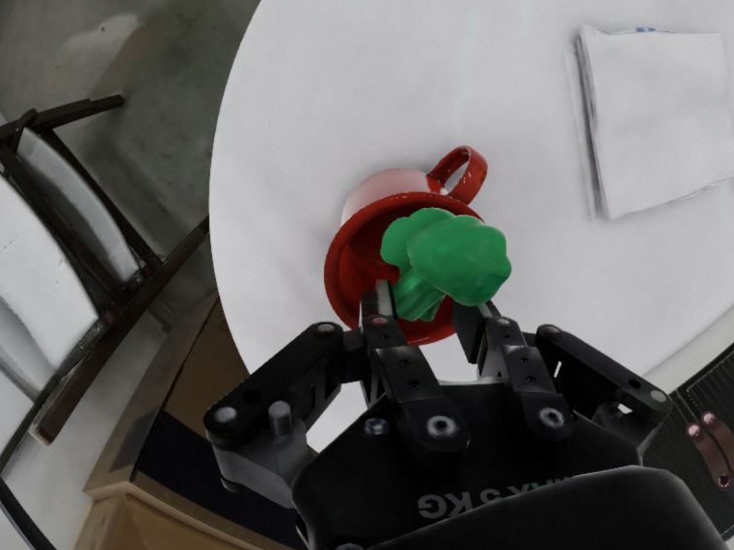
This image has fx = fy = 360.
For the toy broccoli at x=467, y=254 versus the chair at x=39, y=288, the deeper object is the chair.
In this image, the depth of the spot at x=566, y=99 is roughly 205 millimetres.
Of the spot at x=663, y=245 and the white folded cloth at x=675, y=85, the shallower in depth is the white folded cloth at x=675, y=85.
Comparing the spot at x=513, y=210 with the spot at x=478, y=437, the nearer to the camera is the spot at x=478, y=437.
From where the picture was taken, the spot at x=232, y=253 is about 262 millimetres away.
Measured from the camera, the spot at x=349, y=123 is 216 millimetres away.
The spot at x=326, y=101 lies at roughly 208 millimetres from the camera.
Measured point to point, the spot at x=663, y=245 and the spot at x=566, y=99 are 187 millimetres apart.
